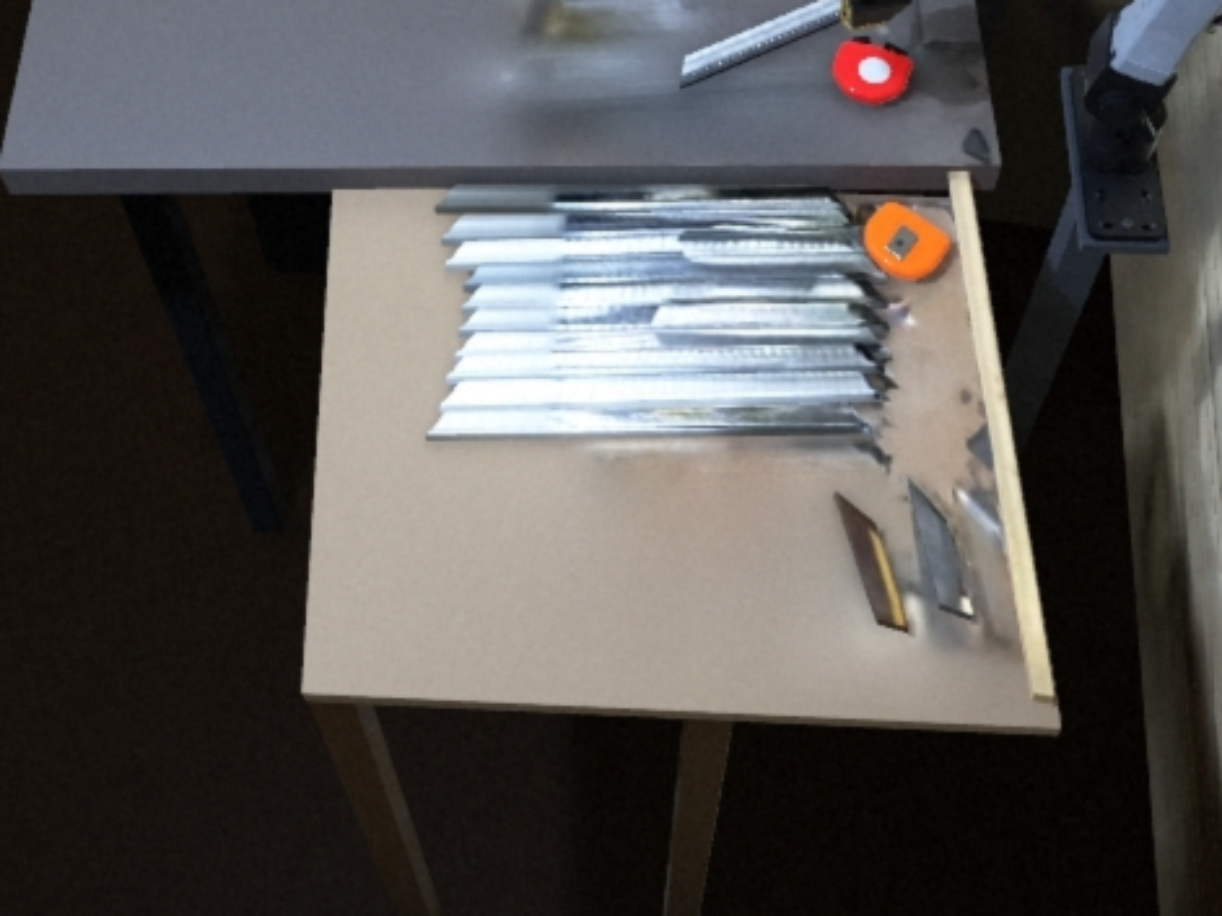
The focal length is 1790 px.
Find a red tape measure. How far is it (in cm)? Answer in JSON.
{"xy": [852, 68], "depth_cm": 174.4}
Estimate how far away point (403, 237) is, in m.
1.702
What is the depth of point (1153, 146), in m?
1.650
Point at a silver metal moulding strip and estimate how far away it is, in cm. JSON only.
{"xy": [735, 55], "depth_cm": 175.9}
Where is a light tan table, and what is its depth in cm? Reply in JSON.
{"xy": [574, 533], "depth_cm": 154.2}
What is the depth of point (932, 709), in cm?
146.1
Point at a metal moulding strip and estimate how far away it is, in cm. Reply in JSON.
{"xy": [740, 242], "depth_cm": 168.6}
